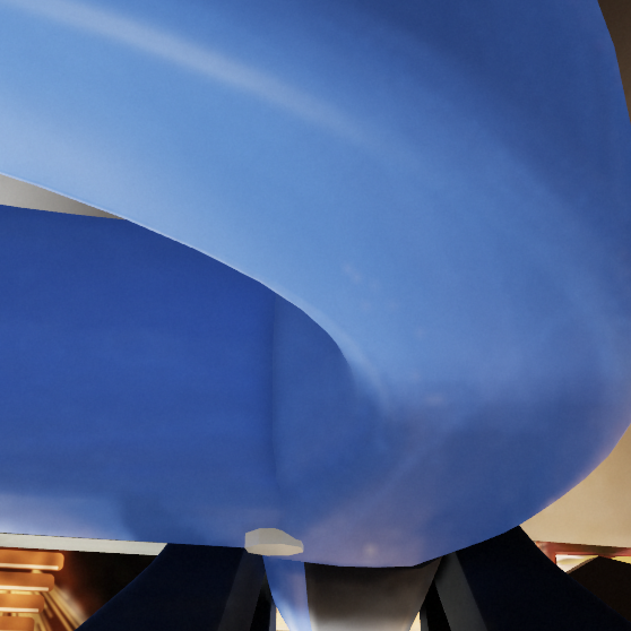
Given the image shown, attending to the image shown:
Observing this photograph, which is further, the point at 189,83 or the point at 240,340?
the point at 240,340

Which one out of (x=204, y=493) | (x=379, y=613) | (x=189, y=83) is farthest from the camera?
(x=379, y=613)

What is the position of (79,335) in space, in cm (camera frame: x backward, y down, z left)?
(-6.5, 0.1, 1.6)

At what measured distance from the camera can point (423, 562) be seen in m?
0.080

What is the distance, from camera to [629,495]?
305 mm

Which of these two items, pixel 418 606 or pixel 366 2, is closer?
pixel 366 2

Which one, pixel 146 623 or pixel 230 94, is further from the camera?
pixel 146 623

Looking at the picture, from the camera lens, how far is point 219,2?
27 millimetres

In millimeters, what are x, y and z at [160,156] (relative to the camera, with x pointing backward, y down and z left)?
(-31, -5, 5)

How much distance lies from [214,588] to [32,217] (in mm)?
32

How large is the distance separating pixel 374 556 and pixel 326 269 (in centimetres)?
4.4

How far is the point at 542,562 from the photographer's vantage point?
8.1 cm

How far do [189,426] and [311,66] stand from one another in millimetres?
39

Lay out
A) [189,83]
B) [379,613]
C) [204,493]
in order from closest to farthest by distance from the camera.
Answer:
[189,83], [204,493], [379,613]

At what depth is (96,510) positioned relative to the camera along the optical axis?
6.6 centimetres

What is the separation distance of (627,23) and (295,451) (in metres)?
0.072

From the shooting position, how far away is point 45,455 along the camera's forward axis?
6.2 centimetres

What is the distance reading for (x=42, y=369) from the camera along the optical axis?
0.063m

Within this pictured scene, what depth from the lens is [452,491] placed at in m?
0.059

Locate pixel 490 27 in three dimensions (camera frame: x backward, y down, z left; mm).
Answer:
(-33, -10, -6)

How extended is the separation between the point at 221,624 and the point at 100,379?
0.022m

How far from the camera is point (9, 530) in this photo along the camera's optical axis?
0.237 feet

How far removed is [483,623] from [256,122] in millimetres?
54
